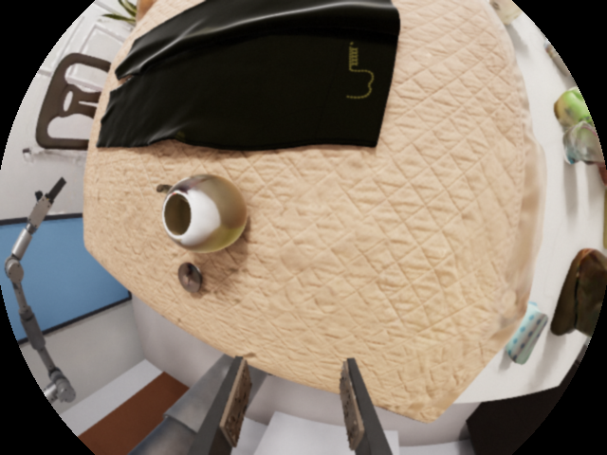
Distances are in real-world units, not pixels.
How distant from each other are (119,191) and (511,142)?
0.628 metres

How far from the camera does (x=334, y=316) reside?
0.747 ft

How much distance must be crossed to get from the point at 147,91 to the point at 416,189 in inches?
18.85

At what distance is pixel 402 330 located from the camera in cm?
20.7

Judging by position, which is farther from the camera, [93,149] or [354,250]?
[93,149]

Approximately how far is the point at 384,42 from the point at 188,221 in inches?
13.07

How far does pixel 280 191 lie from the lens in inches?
9.13

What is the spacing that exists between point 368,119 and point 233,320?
0.982 feet

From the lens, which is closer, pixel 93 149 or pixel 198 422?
pixel 198 422

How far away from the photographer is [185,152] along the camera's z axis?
0.261 metres

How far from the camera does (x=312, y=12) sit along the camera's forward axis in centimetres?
16.9

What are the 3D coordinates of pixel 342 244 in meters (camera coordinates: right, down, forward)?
(0.041, 0.017, 0.217)

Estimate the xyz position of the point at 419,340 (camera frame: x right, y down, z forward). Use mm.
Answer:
(134, 131, 196)

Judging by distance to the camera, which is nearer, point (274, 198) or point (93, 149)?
point (274, 198)

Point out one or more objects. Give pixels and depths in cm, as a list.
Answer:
- round metallic pot (188,218): 23.4 cm
- black cloth (244,90): 22.5 cm
- teapot lid (191,282): 25.8 cm

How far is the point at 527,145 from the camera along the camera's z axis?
135 millimetres

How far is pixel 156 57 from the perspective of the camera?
0.238 metres

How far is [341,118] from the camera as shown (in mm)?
203
